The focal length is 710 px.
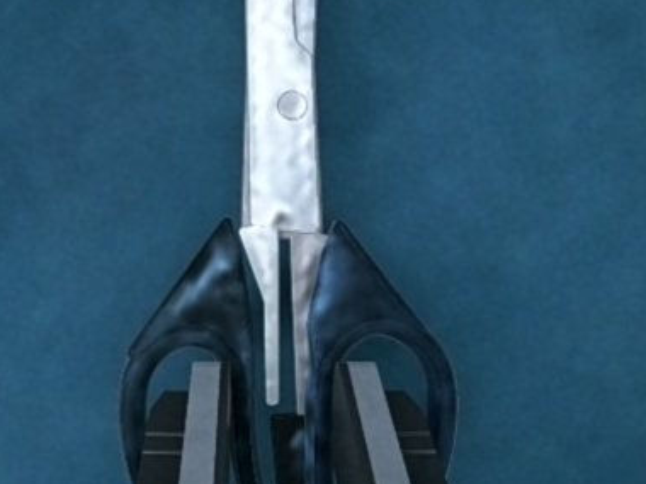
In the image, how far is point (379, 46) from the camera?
0.609 ft

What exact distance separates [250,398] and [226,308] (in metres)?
0.018

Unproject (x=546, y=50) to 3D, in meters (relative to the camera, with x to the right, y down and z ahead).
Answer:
(0.056, -0.049, 0.191)

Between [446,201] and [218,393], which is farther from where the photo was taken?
[446,201]

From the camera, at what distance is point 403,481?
0.106 metres

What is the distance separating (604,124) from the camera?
19.2cm

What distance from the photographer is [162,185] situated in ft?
0.586

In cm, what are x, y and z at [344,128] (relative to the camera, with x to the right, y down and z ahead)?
(0.5, -2.9, 18.4)

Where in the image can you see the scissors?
[322, 279]

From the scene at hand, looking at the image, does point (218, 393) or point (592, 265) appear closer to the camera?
point (218, 393)

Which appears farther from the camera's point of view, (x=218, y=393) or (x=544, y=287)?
(x=544, y=287)

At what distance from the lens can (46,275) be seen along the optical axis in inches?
6.88

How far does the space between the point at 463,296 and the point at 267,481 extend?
68 millimetres

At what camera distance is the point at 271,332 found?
0.137 metres

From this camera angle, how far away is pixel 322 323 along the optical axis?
13.7 cm

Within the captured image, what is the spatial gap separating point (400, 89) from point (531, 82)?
0.110ft

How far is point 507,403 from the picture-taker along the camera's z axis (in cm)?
18.8

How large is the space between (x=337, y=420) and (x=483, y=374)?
68mm
